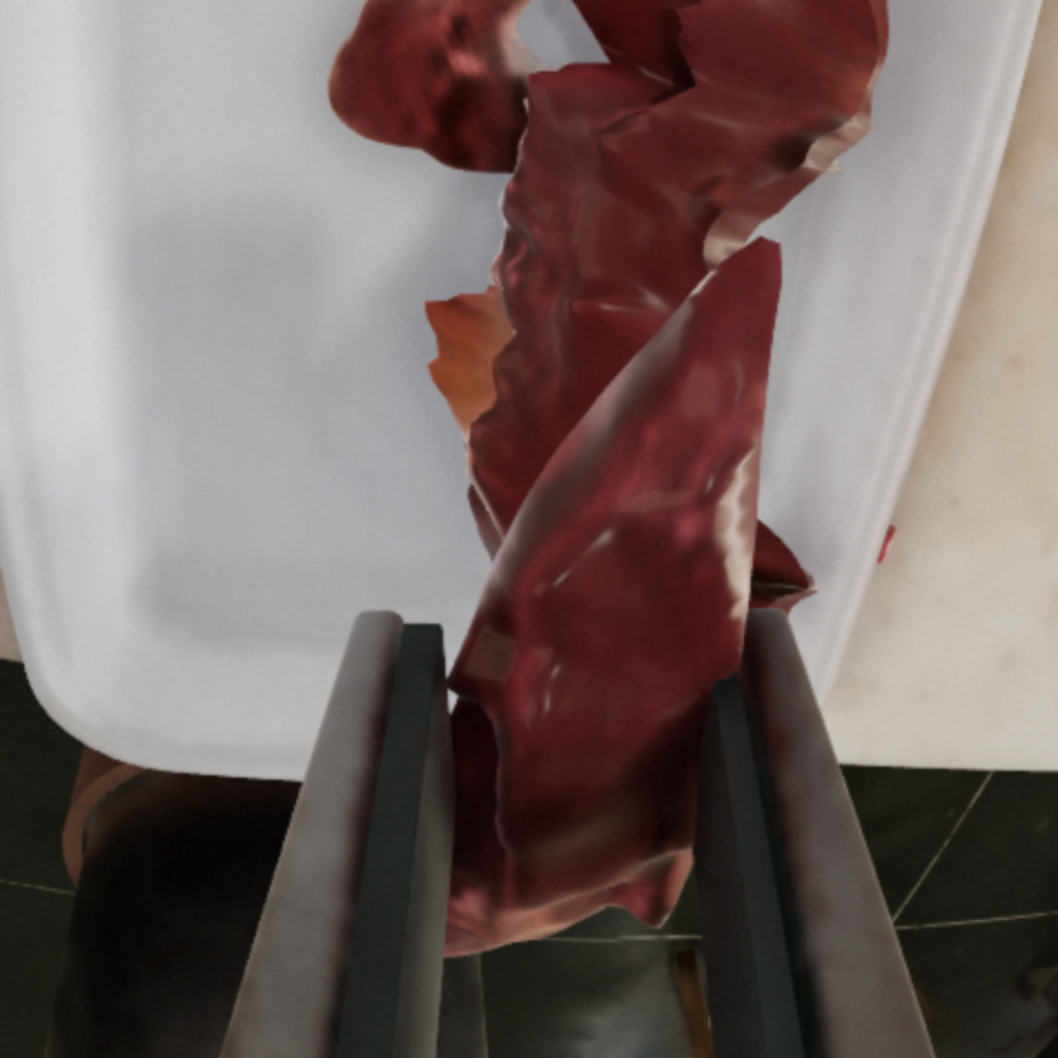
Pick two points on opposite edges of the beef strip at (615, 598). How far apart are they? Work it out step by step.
Actual size ≈ 1.9 cm
Edge pixels: (483, 584), (747, 612)
Size in the image = √((747 - 483)² + (612 - 584)²) = 265 px
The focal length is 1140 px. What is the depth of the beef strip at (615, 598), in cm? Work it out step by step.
Distance = focal length · actual size / size in the image = 1140 · 1.9 / 265 = 8.2 cm
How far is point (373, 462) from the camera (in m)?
0.19
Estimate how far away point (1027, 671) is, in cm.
23.3
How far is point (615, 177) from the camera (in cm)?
14.3
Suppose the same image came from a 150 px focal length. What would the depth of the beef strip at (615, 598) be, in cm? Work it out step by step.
Distance = focal length · actual size / size in the image = 150 · 1.9 / 265 = 1.1 cm
